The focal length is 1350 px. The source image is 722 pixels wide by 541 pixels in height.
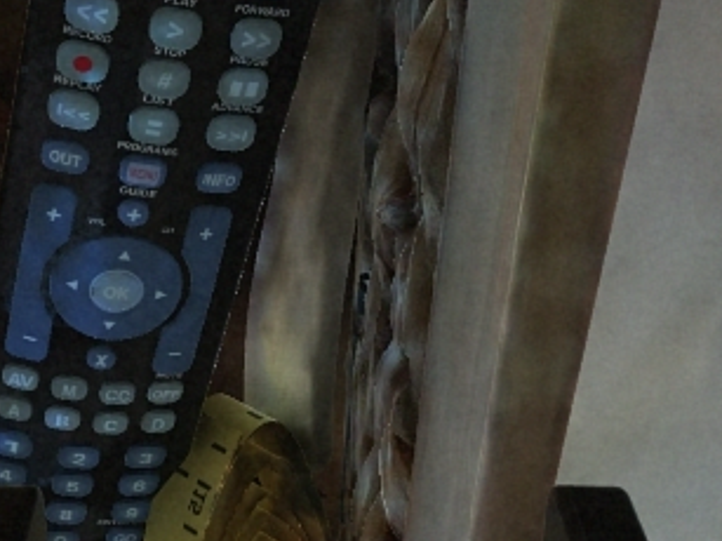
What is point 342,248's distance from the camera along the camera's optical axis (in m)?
0.276

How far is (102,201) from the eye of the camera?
0.795 feet

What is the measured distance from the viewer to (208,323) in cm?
26.7

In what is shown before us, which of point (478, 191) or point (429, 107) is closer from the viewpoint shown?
point (478, 191)

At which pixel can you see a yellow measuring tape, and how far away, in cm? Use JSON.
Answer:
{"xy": [217, 513], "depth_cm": 28.9}

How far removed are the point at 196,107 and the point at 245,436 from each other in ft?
0.273

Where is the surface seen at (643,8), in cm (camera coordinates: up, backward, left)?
(2.5, -13.2, -2.7)

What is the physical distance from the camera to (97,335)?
260 mm

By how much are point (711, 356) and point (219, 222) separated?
0.142 m

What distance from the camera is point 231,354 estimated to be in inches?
12.27

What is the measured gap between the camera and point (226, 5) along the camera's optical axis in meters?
0.223

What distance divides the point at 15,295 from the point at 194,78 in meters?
0.058

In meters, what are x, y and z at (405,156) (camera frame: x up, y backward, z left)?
(0.020, -0.235, -0.008)

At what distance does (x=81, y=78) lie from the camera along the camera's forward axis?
226 millimetres

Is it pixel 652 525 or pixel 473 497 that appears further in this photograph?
pixel 652 525

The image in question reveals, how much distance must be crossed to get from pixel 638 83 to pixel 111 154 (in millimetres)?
123

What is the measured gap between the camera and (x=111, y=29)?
8.70 inches

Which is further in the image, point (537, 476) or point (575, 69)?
point (537, 476)
